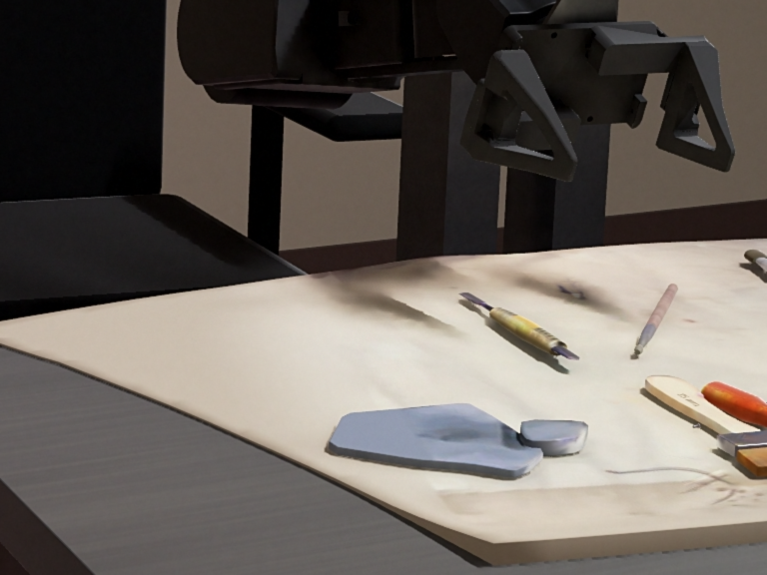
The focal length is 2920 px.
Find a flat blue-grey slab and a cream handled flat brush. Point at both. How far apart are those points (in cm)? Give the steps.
Flat blue-grey slab: pixel (485, 446), depth ≈ 138.6 cm
Cream handled flat brush: pixel (663, 388), depth ≈ 149.1 cm
Offset across the image ≈ 9.8 cm
Depth offset = 149.1 − 138.6 = 10.5 cm
Straight-line distance = √(offset across the image² + depth offset²) = √(9.8² + 10.5²) = 14.4 cm
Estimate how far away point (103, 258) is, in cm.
283.9
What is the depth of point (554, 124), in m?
1.581
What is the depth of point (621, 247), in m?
1.817
